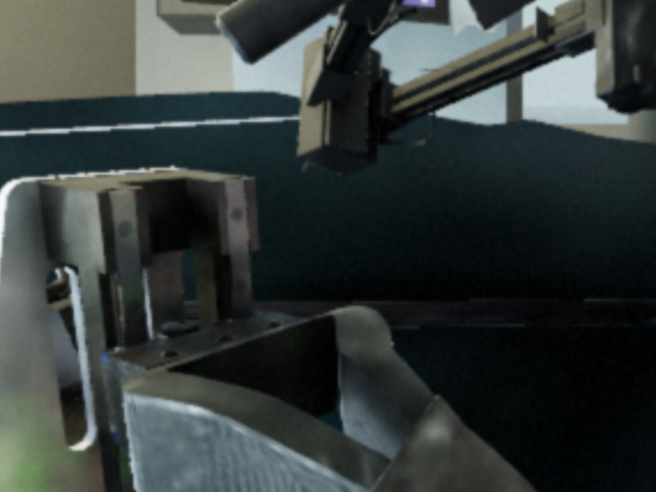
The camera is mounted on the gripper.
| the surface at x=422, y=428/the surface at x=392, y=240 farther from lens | the surface at x=392, y=240 |
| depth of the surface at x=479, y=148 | 80.8 centimeters |
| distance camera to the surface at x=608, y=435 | 69.8 centimeters |
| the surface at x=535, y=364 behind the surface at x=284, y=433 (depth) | 55.4 centimeters |
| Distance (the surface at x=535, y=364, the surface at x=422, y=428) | 57.0 centimeters |
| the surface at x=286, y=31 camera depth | 39.5 centimeters |
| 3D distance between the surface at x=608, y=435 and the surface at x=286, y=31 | 46.1 centimeters |
